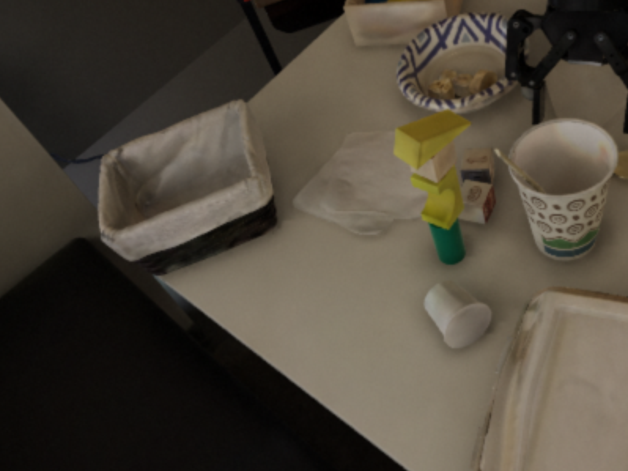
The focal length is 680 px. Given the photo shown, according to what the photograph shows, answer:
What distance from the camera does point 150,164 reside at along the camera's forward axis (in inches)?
32.29

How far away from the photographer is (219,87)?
220.0 cm

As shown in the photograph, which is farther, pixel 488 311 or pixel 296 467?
pixel 296 467

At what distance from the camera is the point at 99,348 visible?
1090 mm

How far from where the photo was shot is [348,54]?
3.022 feet

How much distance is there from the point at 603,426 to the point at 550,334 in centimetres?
7.9

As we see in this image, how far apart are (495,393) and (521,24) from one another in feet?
1.070

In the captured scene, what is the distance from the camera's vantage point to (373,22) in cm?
88.4

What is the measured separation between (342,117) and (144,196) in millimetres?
258

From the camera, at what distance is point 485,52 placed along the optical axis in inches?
32.23

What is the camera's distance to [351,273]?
2.302 feet

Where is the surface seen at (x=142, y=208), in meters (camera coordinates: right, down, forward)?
(-0.204, -0.031, 0.842)

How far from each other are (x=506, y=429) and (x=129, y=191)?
0.527m

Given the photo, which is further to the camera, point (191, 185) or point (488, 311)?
point (191, 185)

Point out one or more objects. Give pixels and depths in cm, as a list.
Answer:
- yellow roof block (433, 137): 54.3 cm
- white napkin (361, 224): 73.4 cm
- small white container (476, 317): 59.3 cm
- patterned paper cup (584, 163): 60.5 cm
- basket (170, 226): 71.7 cm

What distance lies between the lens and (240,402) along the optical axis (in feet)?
3.122

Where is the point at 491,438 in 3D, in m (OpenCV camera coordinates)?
(0.130, 0.149, 0.486)

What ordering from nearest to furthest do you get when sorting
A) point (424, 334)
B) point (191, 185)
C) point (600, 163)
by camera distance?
point (600, 163) → point (424, 334) → point (191, 185)
